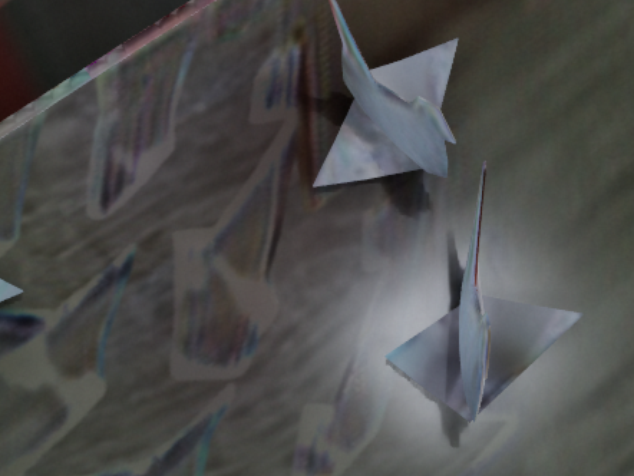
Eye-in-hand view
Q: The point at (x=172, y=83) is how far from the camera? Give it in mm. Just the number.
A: 302
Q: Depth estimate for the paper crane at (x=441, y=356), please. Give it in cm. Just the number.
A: 27.9
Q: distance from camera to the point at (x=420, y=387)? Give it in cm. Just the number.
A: 27.8
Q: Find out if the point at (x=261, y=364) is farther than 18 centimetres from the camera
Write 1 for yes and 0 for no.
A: 1
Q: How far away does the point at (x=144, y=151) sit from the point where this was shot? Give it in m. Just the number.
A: 0.296
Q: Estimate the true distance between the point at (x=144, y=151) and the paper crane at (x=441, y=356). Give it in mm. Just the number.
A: 95
